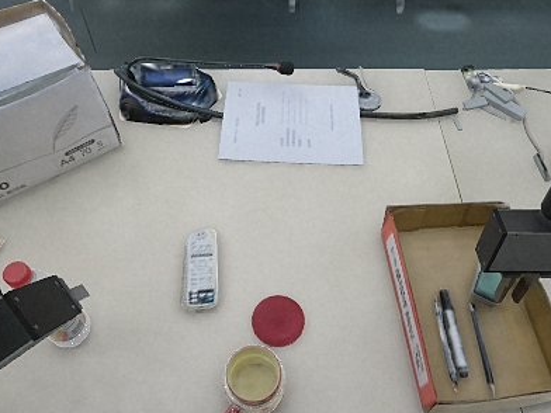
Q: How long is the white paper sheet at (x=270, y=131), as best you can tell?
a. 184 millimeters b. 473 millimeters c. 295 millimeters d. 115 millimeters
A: c. 295 millimeters
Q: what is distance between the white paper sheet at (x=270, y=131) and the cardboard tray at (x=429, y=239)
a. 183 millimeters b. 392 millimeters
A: b. 392 millimeters
